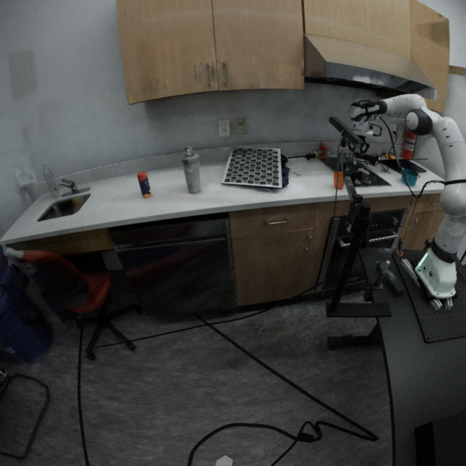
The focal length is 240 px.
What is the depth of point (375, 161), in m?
1.43
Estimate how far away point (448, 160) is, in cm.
54.3
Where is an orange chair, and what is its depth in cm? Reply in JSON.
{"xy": [84, 294], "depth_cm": 102.9}
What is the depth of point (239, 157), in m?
1.39
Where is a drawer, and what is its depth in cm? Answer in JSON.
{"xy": [266, 220], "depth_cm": 115.0}
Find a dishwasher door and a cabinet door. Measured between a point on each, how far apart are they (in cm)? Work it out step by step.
Dishwasher door: pixel (196, 264), depth ≈ 123.9 cm
Cabinet door: pixel (258, 267), depth ≈ 134.3 cm
Offset in the image plane ≈ 34.2 cm
Depth offset = 134.3 − 123.9 = 10.4 cm
Distance = √(offset in the image plane² + depth offset²) = √(34.2² + 10.4²) = 35.7 cm
